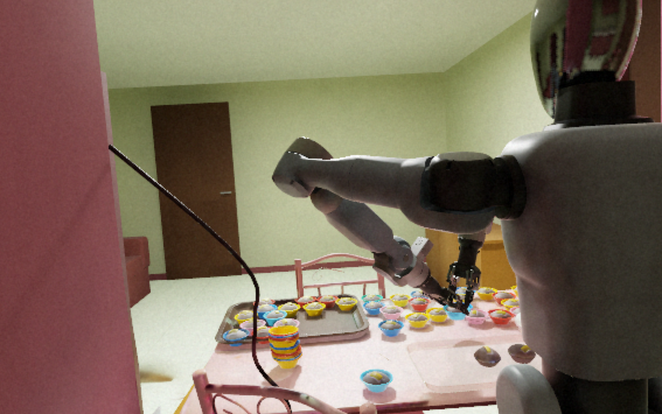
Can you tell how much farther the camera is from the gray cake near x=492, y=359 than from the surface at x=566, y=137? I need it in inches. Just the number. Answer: 17.1
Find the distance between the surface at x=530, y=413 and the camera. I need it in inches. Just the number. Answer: 25.2
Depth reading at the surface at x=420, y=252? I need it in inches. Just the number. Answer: 42.8
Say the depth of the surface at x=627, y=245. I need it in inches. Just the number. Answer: 22.3
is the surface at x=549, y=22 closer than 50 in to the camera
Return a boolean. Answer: true
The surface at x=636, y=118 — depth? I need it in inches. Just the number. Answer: 23.3
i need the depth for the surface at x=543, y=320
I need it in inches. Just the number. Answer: 26.1
